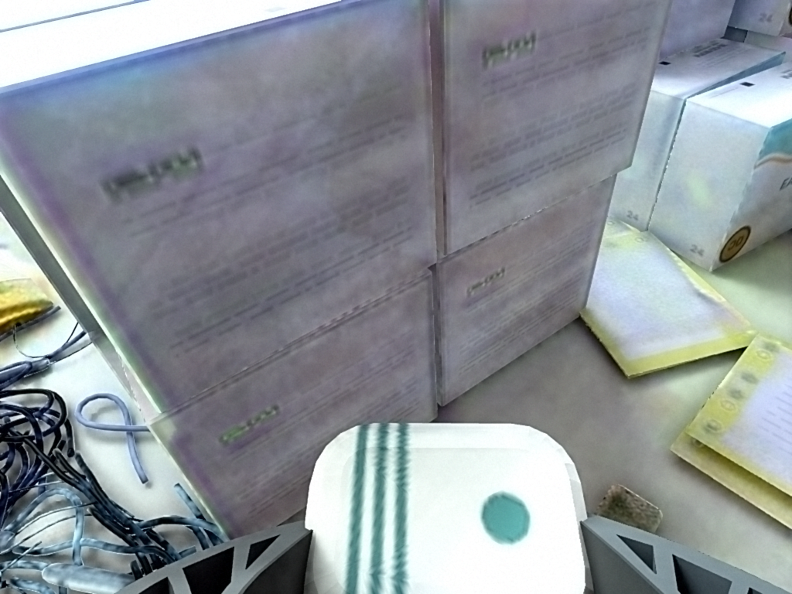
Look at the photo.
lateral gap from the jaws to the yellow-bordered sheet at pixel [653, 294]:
4.8 inches right
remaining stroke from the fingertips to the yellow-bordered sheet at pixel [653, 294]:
6.9 inches
